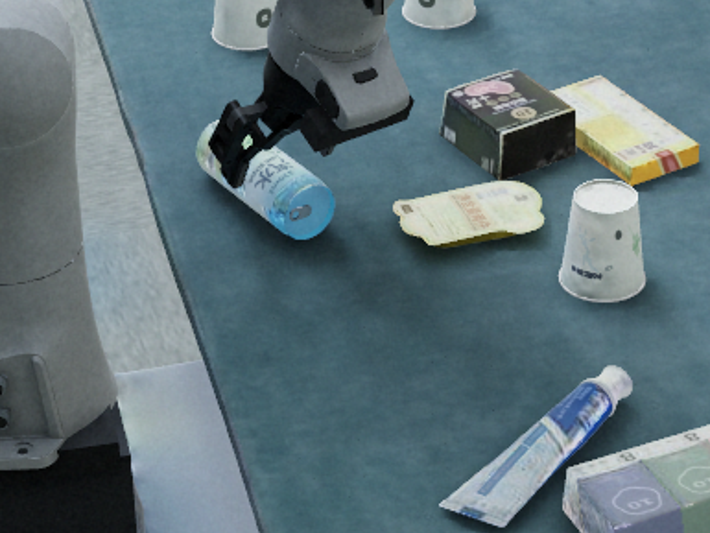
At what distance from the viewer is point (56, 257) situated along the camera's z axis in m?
1.97

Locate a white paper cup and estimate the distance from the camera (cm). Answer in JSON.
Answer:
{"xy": [602, 270], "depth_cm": 219.6}

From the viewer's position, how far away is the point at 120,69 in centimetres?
255.2

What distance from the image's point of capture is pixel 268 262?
2.27 m

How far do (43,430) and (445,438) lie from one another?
0.31m

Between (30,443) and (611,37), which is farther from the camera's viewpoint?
(611,37)

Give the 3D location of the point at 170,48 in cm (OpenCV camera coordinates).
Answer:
(-17.7, -20.9, 258.3)

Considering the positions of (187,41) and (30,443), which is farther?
(187,41)

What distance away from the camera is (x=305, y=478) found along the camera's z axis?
6.627 ft

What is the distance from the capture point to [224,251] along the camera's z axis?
228.3 cm

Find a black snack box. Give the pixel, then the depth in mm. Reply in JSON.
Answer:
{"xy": [511, 122], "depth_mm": 2364}

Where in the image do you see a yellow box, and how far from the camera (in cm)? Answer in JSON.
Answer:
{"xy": [613, 131], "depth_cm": 240.1}

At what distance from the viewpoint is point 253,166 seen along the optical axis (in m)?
2.30

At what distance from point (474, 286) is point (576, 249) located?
0.09 m

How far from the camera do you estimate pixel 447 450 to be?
2046mm

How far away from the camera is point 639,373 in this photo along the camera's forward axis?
2.13m

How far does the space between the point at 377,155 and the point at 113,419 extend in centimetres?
44.0

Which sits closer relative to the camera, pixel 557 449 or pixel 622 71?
pixel 557 449

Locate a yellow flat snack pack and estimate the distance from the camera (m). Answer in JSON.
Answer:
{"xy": [482, 213], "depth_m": 2.299}

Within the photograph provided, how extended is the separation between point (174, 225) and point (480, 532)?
489mm

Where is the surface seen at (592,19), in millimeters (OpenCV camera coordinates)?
(231, -240, 2619)
